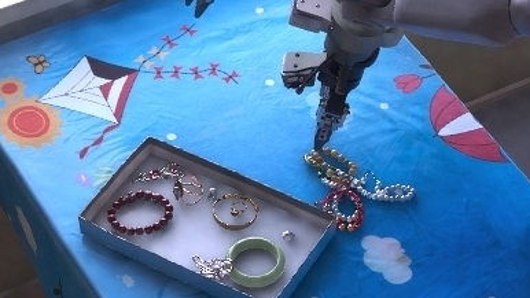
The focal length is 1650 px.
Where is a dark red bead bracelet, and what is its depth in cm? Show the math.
Location: (168, 217)
Endpoints: (107, 213), (171, 213)
Size in the image = 171 − 107 = 64 px
True size ≈ 8.8 cm
Distance = focal length × true size ÷ size in the image = 1650 × 8.8 ÷ 64 = 226.9 cm
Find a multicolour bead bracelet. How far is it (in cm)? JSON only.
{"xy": [341, 158], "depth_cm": 232.1}
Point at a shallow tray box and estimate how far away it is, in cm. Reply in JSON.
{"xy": [198, 221], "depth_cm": 224.7}
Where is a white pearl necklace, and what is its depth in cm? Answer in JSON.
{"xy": [412, 191], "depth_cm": 229.2}
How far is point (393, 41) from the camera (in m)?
2.080
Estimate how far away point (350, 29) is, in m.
2.053
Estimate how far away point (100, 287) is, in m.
2.171
